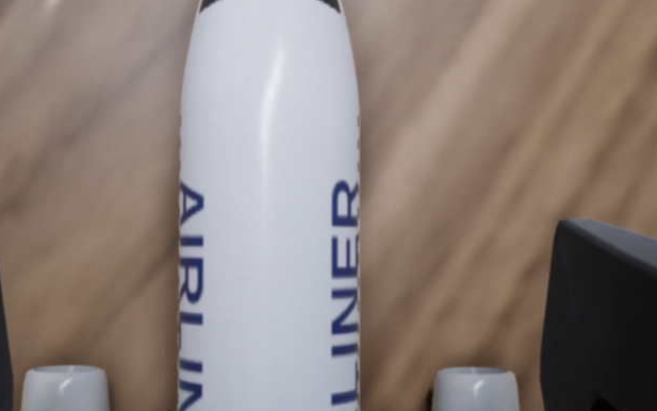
Prompt: Depth reading at the toy airplane at column 248, row 215 in cm?
Response: ~11.2 centimetres

Prompt: Estimate the camera's range to pixel column 86, row 133. (Unit: cm)
Response: ~13.6 centimetres

Prompt: Find the depth of pixel column 366, row 315. (Unit: cm)
Response: ~13.6 centimetres

Prompt: Could you tell me how far apart the toy airplane at column 248, row 215 and pixel column 421, row 151 really are in cm?
Response: ~3.2 centimetres

Prompt: Would you say pixel column 649, row 292 lies more than 3 centimetres from where the camera is? True or false?
Response: True

Prompt: Report the depth value at pixel column 631, row 133. (Unit: cm)
Response: ~13.8 centimetres

Prompt: how far is pixel column 430, row 363 from pixel column 86, row 133 in real life
(Unit: cm)
Response: ~4.7 centimetres

Prompt: camera to pixel column 421, row 151 distance pls
(Unit: cm)
Response: ~13.7 centimetres

